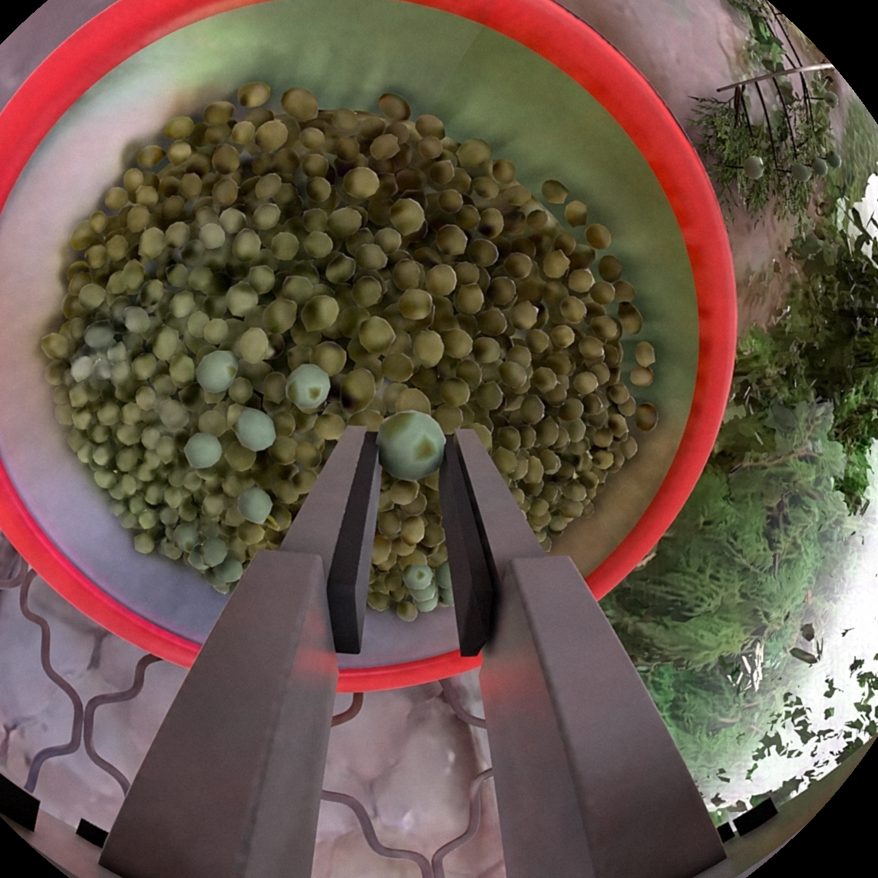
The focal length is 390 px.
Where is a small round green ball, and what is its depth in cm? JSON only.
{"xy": [419, 444], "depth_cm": 6.7}
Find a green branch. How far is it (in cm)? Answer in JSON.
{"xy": [738, 166], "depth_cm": 13.5}
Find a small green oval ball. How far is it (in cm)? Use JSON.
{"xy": [249, 503], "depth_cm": 13.6}
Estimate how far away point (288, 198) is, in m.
0.114
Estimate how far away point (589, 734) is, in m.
0.017
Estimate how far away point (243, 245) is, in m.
0.111
